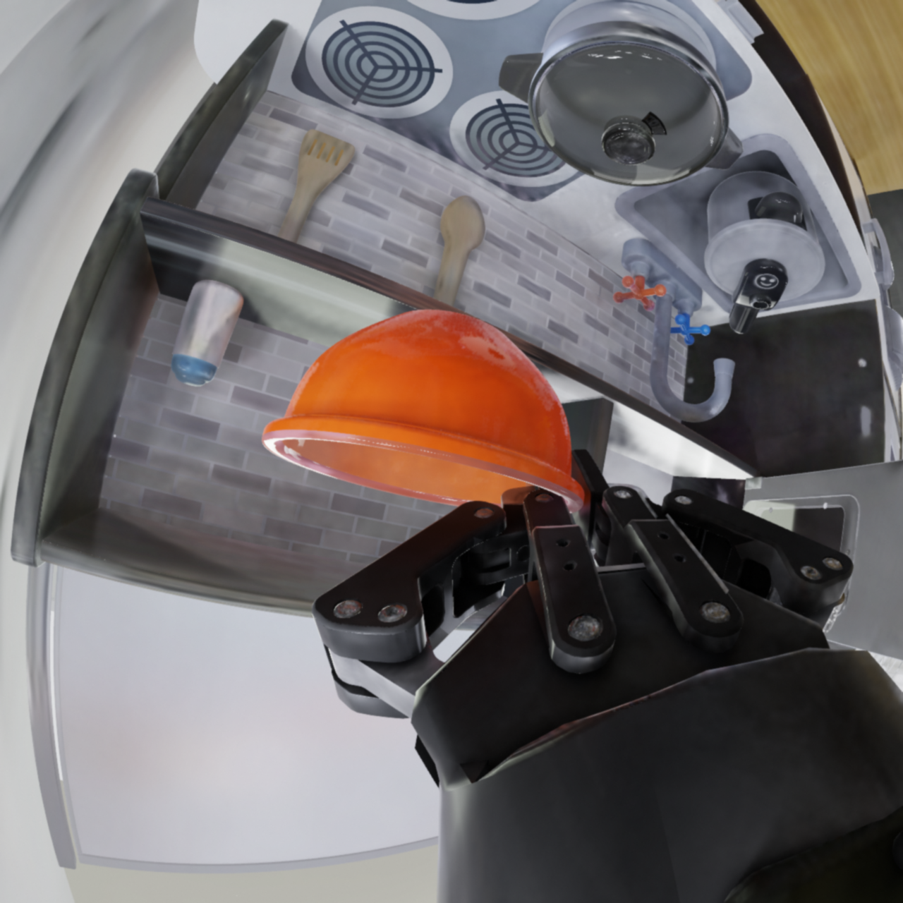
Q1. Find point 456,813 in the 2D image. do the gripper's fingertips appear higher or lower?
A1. higher

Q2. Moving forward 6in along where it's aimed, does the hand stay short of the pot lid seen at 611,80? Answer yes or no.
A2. no

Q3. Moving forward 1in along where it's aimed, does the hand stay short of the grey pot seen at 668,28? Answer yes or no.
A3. yes

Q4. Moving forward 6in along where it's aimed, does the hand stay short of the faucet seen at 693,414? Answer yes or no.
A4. yes

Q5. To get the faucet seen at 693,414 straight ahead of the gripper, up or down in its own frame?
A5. down

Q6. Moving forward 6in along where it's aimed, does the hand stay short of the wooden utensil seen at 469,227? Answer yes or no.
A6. yes

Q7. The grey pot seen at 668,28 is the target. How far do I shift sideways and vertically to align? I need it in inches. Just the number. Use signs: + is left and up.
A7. (-3.0, 9.0)

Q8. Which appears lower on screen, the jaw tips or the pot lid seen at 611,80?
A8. the jaw tips

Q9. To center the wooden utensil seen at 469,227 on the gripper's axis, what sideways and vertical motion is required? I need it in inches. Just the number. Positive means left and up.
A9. (1.2, 4.8)

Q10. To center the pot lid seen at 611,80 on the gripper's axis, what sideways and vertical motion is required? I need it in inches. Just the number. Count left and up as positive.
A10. (-1.6, 7.4)

